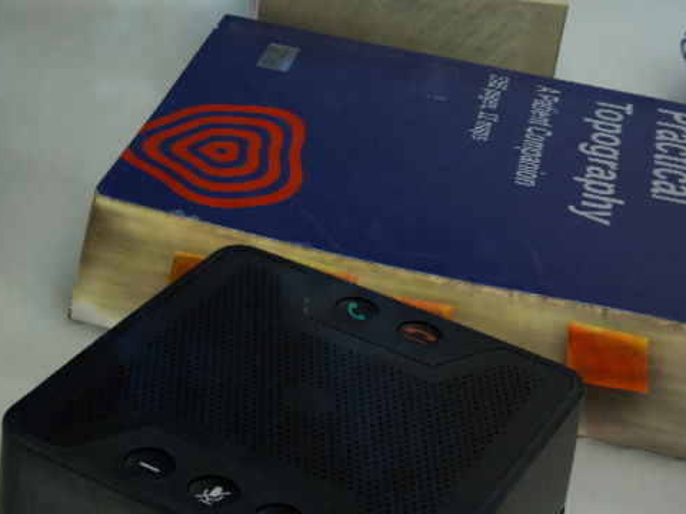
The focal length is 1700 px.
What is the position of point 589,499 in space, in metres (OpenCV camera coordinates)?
(0.077, 0.076, 0.534)

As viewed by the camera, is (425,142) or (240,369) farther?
(425,142)

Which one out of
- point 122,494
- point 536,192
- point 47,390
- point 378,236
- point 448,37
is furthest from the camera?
point 448,37

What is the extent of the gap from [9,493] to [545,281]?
20.8 cm

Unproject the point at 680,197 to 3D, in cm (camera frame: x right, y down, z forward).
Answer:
(12.3, -2.2, 62.0)

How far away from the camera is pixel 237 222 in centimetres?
56.2

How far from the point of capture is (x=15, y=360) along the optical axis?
0.560 metres

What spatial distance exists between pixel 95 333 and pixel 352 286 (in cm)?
12.6

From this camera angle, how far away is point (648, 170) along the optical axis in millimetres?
636

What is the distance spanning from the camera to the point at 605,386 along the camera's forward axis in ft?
1.779

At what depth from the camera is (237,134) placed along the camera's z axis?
61.8 centimetres

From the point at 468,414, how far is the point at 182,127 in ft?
0.707

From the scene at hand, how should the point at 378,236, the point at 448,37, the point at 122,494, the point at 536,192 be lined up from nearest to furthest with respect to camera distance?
the point at 122,494 → the point at 378,236 → the point at 536,192 → the point at 448,37

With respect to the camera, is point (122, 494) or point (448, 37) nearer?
point (122, 494)

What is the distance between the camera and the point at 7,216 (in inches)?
25.17

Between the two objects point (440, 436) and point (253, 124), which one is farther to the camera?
point (253, 124)

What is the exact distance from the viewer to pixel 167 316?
465 millimetres

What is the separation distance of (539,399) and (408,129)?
20.9cm

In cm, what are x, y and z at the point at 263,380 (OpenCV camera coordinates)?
(-2.1, 3.2, 44.4)

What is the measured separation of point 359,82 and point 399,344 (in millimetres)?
226

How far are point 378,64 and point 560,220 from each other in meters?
0.132

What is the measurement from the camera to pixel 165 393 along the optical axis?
17.09 inches

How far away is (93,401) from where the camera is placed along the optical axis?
1.401 feet
